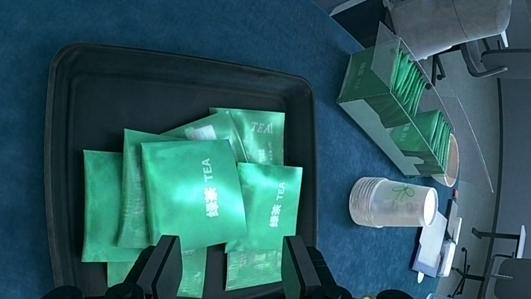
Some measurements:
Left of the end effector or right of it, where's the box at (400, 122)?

Right, no doubt.

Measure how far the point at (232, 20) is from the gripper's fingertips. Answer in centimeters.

Looks like 28.0 centimeters.

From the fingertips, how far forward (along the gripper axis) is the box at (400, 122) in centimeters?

That'd be 26.1 centimeters.

